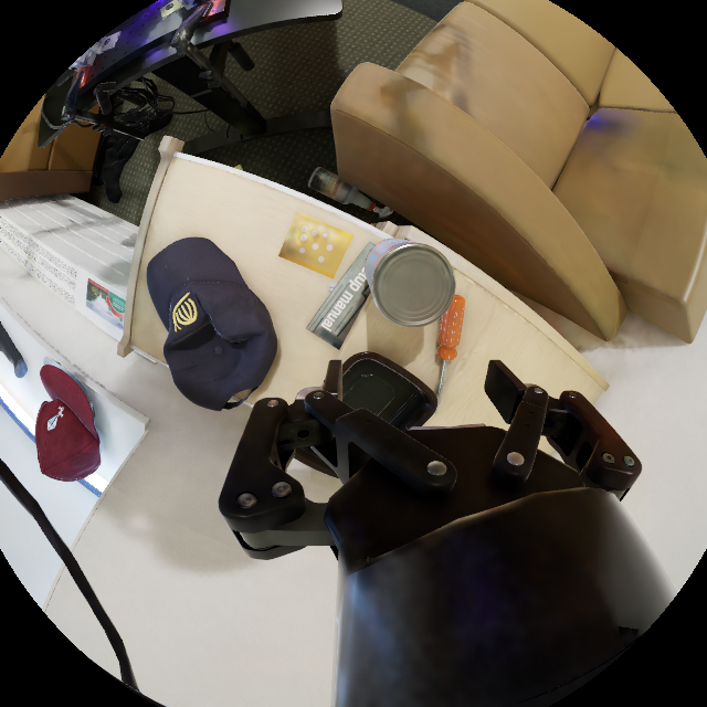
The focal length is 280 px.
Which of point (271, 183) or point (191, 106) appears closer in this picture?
point (271, 183)

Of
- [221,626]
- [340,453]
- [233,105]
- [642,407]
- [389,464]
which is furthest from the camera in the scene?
[233,105]

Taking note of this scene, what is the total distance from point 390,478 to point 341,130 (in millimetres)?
460

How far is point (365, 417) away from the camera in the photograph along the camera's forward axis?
0.293 ft

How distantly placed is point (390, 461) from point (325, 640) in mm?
428

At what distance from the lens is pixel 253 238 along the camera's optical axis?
34.0 centimetres

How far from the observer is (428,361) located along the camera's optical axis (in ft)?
1.272

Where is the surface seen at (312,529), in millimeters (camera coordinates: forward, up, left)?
(62, -46, 11)

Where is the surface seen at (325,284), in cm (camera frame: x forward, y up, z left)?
(37.3, 9.5, 3.9)

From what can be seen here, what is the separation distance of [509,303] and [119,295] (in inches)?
29.01

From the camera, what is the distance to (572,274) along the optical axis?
36.3 centimetres

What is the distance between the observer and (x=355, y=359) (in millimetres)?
334

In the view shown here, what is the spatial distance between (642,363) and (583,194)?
1.327ft

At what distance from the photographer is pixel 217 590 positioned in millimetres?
250

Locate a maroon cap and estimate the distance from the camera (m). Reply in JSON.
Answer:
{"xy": [65, 425], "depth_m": 0.308}

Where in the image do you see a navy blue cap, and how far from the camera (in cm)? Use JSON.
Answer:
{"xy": [229, 338], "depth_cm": 35.7}

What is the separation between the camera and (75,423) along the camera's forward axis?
32.8cm

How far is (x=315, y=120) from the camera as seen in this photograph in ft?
2.348

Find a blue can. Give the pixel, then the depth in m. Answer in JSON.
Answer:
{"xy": [400, 277], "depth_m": 0.226}

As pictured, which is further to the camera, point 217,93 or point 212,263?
point 217,93
